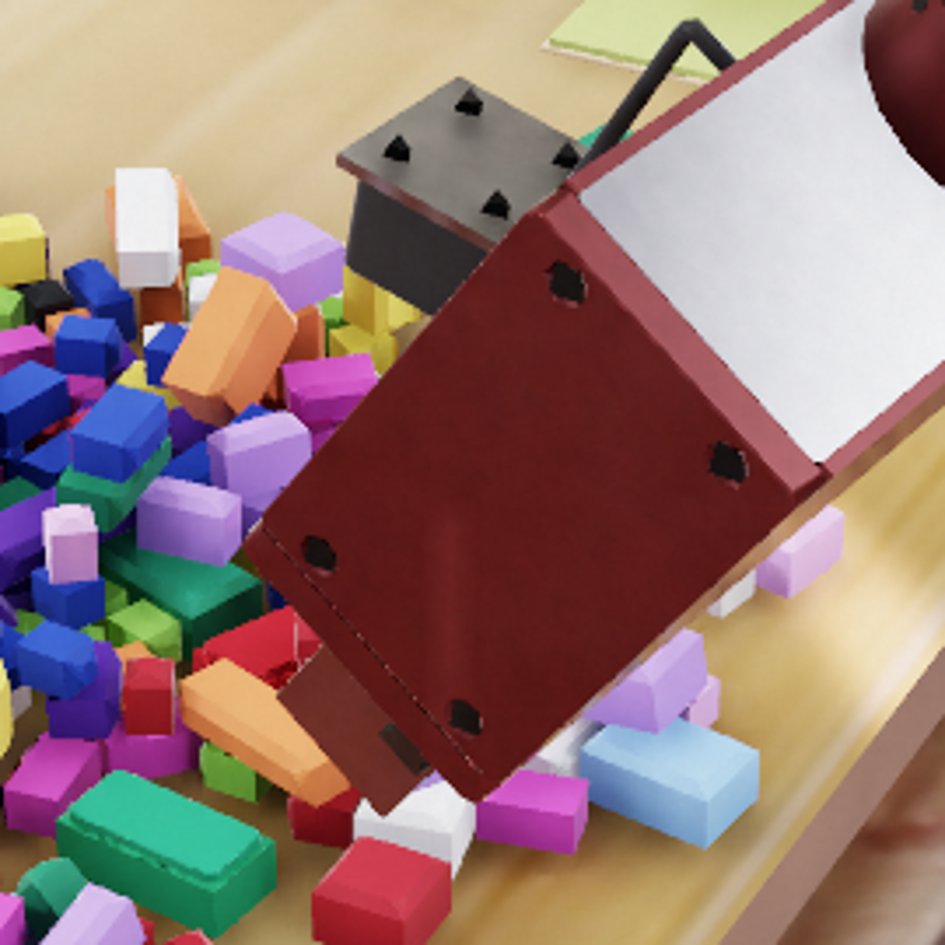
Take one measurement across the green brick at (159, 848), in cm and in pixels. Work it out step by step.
Real size: about 3.4 cm
Edges: (69, 808), (265, 897)
Size in the image = sqrt((265 - 69)^2 + (897 - 808)^2) = 215 px
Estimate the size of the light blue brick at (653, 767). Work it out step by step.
Real size: about 2.8 cm
Edges: (589, 742), (748, 805)
Size in the image = sqrt((748 - 589)^2 + (805 - 742)^2) = 171 px
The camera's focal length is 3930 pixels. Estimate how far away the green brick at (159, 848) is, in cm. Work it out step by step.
Distance from the camera = focal length * real size / size in the image = 3930 * 3.4 / 215 = 62.1 cm
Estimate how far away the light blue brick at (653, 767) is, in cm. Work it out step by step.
Distance from the camera = focal length * real size / size in the image = 3930 * 2.8 / 171 = 64.4 cm
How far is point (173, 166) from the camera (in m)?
0.816
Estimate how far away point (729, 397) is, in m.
0.415
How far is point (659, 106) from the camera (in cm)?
83.6
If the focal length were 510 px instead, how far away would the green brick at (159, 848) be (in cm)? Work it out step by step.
Distance from the camera = focal length * real size / size in the image = 510 * 3.4 / 215 = 8.1 cm
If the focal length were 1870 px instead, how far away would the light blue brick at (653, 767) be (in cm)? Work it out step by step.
Distance from the camera = focal length * real size / size in the image = 1870 * 2.8 / 171 = 30.6 cm
